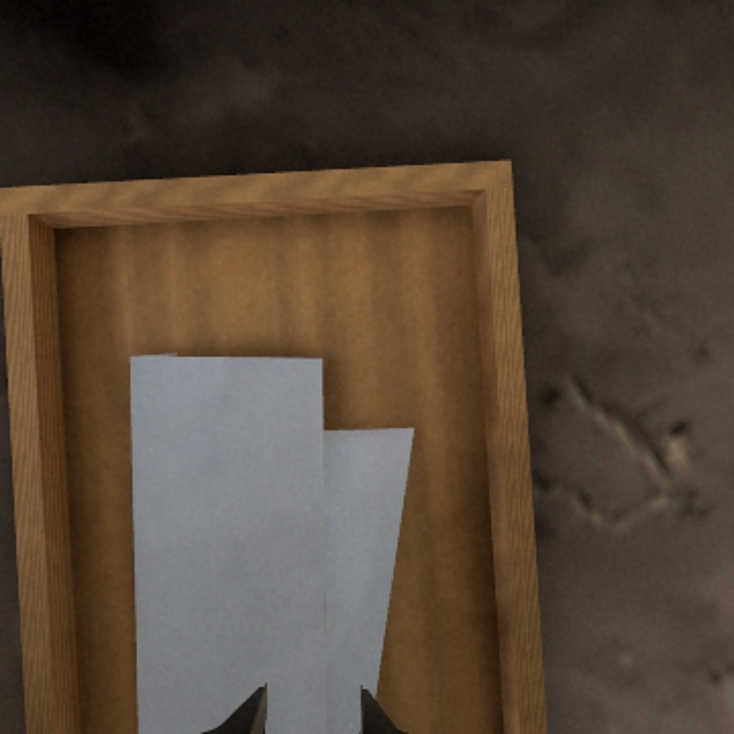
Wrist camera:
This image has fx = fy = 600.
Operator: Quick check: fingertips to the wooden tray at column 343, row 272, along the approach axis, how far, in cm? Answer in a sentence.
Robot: In the gripper's forward direction, the gap from the tips to the wooden tray at column 343, row 272 measures 3.6 centimetres.
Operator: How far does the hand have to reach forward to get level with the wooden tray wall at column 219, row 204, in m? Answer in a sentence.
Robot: Along the tool axis, the wooden tray wall at column 219, row 204 sits beyond the tool tip by 0.020 metres.
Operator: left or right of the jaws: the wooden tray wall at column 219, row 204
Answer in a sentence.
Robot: In the photo, the wooden tray wall at column 219, row 204 is found to the left of the gripper.
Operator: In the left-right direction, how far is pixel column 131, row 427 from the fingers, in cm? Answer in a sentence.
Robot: The lateral move that lines the hand up with pixel column 131, row 427 is 5.9 centimetres left.
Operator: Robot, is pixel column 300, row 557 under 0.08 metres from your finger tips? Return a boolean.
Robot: True
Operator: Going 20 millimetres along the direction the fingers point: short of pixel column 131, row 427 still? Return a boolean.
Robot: True
